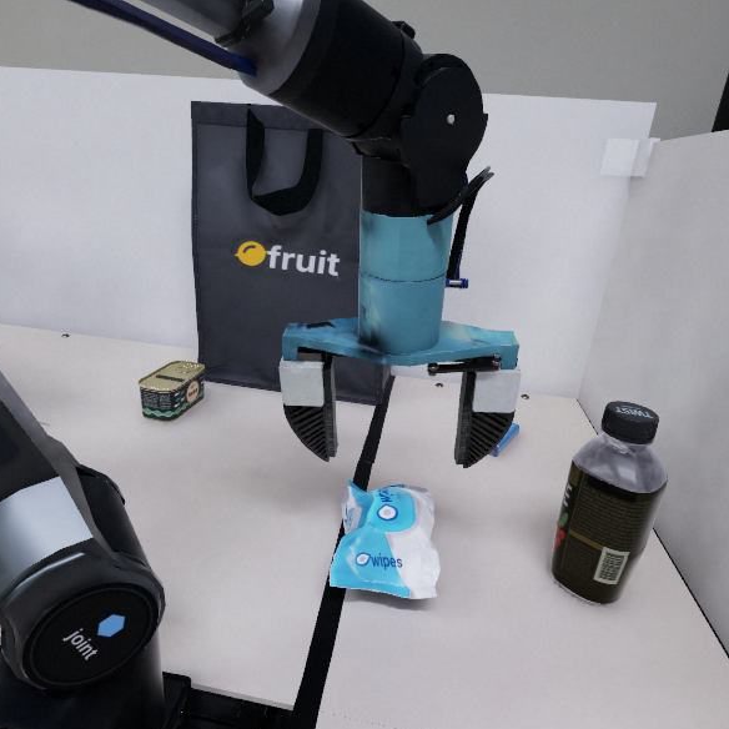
Between the dark bottle at (633, 481) and the spot at (643, 13), the one that lies farther from the camera is the spot at (643, 13).
The camera is separated from the spot at (489, 381) by 357 mm.
The distance between the lens and the spot at (443, 81) is 249 mm.
The range from the camera to the spot at (86, 26) is 1546 mm.
The spot at (15, 497) is at a depth of 204 mm.
The camera is separated from the spot at (8, 250) by 910 mm.
